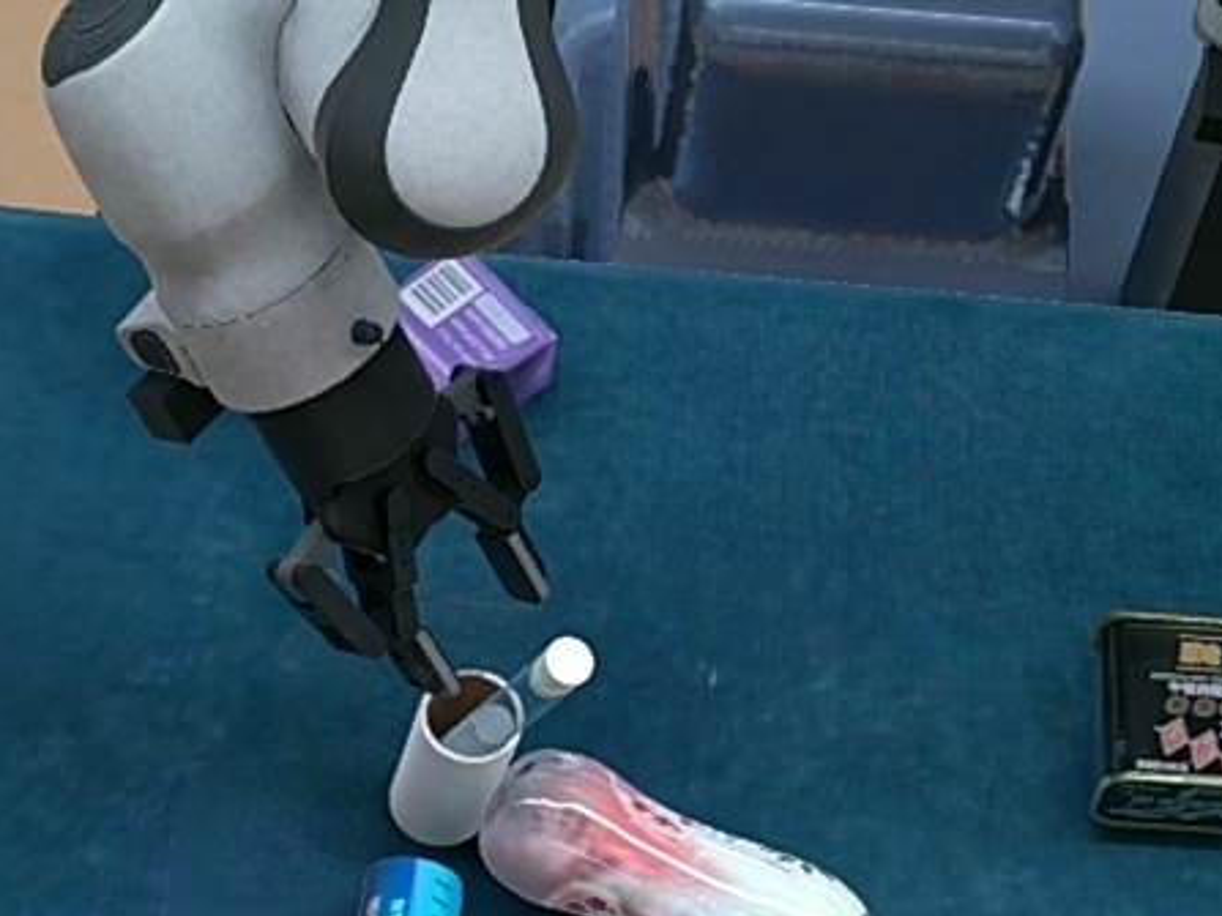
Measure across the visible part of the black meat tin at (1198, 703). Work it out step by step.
Actual size ≈ 10.2 cm
Edges: (1198, 612), (1198, 830)
Apparent size = 830 − 612 = 218 px
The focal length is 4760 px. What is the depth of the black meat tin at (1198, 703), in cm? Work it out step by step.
Distance from the camera = focal length × actual size / apparent size = 4760 × 10.2 / 218 = 222.7 cm
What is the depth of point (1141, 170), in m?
2.807
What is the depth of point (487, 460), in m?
2.055
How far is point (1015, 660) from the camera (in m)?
2.262
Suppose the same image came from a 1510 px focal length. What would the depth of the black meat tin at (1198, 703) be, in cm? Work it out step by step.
Distance from the camera = focal length × actual size / apparent size = 1510 × 10.2 / 218 = 70.7 cm
